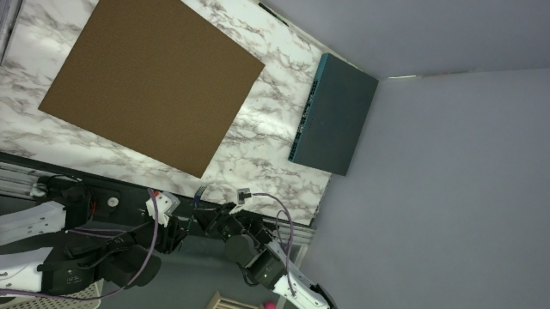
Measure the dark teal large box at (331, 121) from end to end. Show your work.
Real size ≈ 44.3 cm
Edges: (316, 169), (351, 65)
Apparent size = √((351 − 316)² + (169 − 65)²) = 110 px
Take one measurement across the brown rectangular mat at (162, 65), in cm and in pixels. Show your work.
Real size ≈ 47.2 cm
Edges: (118, 144), (194, 11)
Apparent size = √((194 − 118)² + (144 − 11)²) = 153 px
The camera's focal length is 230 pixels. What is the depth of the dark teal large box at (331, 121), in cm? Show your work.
Depth = focal length × real size ÷ apparent size = 230 × 44.3 ÷ 110 = 92.6 cm
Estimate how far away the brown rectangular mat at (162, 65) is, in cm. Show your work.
Depth = focal length × real size ÷ apparent size = 230 × 47.2 ÷ 153 = 71.0 cm
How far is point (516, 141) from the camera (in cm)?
59.1
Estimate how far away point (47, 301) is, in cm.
70.4
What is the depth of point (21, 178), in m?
0.643
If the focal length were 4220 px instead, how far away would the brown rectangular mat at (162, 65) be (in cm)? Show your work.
Depth = focal length × real size ÷ apparent size = 4220 × 47.2 ÷ 153 = 1301.9 cm
